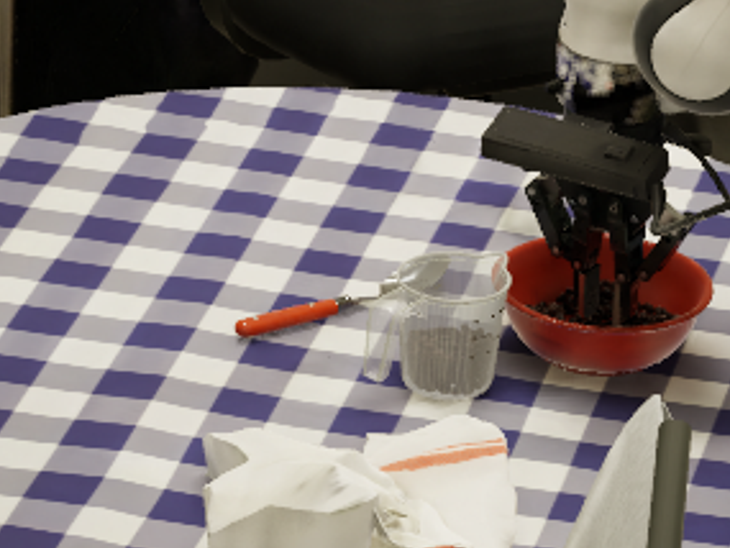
Prompt: Length of the straight line joining the spoon at (285, 318) and the white towel at (334, 541) (centimeters)? Roughly is fine.
Response: approximately 43 cm

Prompt: I need to know if the clear plastic container at (431, 321) is closer than 200 cm to the camera.
Response: no

Prompt: Could you figure out which of the white towel at (334, 541) and pixel (713, 198) is farther away?
Response: pixel (713, 198)

Prompt: Given 700 cm, is the spoon at (285, 318) nearer the camera than that?
Response: yes

Prompt: dist the clear plastic container at (431, 321) to pixel (398, 492) (centimeters)? Roughly is fine.
Response: approximately 20 cm

Prompt: Where along the depth axis is pixel (149, 326), counting from the camera (centimeters)? Roughly is fine.
Response: approximately 450 cm

Prompt: In three-dimensional space, how far apart are pixel (149, 326) and pixel (116, 521) (centimeters)? Roughly is fine.
Response: approximately 30 cm

Prompt: Tell me how far into the scene pixel (116, 521) sits, measured from the camera. Measure in centimeters. Roughly is fine.
Response: approximately 423 cm

